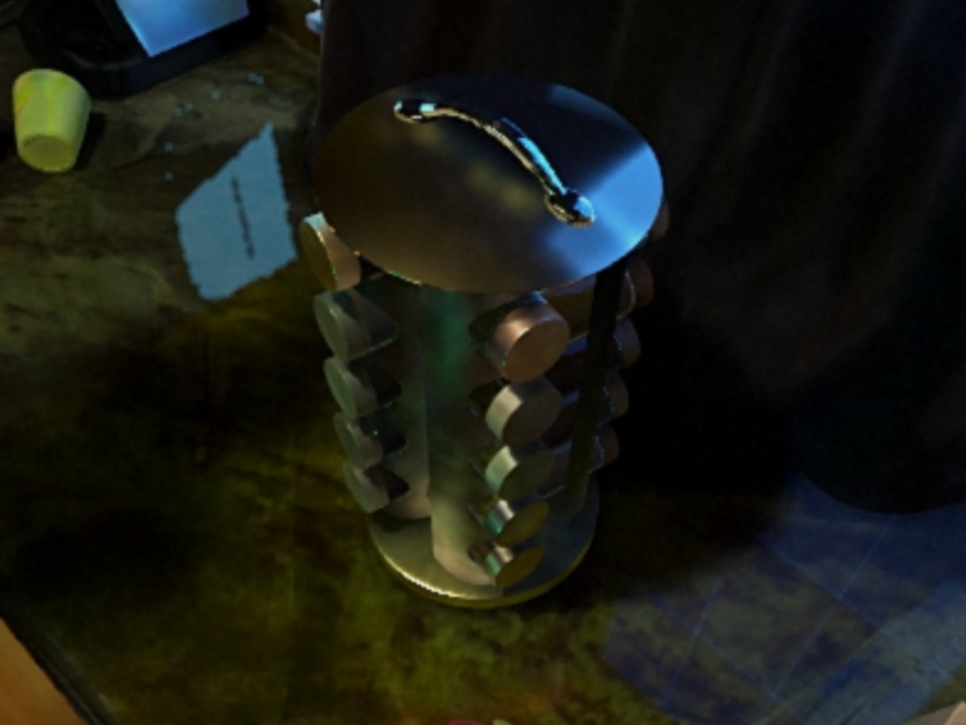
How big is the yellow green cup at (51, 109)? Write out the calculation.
Physical size ≈ 10.3 cm
Opposite edges: (51, 72), (51, 172)
Apparent size = 172 − 72 = 100 px
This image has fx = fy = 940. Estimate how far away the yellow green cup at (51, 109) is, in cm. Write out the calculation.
Depth = focal length × physical size / apparent size = 940 × 10.3 / 100 = 96.8 cm
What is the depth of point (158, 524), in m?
0.747
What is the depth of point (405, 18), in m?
0.910
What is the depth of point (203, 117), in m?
1.072
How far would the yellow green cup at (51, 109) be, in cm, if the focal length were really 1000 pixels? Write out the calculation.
Depth = focal length × physical size / apparent size = 1000 × 10.3 / 100 = 103.0 cm
